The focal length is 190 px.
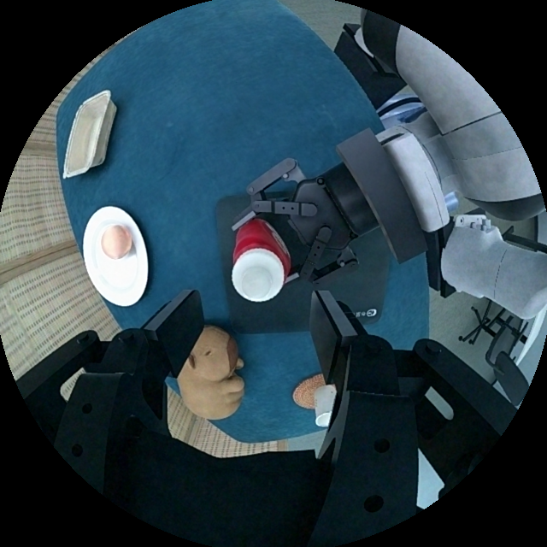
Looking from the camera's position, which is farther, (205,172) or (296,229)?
(205,172)

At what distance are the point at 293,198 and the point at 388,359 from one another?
17.4 centimetres

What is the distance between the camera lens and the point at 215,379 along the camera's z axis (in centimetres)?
27.4

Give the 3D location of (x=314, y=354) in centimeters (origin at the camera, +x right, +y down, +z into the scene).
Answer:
(8.5, 16.9, 37.3)

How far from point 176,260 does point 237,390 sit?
9.88 inches

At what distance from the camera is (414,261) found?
0.310 m

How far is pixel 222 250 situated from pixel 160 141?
0.236 metres

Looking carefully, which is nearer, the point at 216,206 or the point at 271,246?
the point at 271,246

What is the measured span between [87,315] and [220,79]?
78.6 cm

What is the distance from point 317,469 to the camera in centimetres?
1.8

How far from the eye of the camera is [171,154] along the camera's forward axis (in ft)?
0.826

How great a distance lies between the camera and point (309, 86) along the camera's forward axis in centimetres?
21.4

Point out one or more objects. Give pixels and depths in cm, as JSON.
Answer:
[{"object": "beige rectangular food box", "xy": [93, 155], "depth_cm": 19.1}]

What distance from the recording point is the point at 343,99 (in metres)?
0.220

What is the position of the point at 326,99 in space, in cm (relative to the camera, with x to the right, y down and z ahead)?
(8.8, -29.2, 22.2)

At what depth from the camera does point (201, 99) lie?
0.721 feet

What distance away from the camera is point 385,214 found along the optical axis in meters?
0.105

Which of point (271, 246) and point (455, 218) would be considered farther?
point (455, 218)
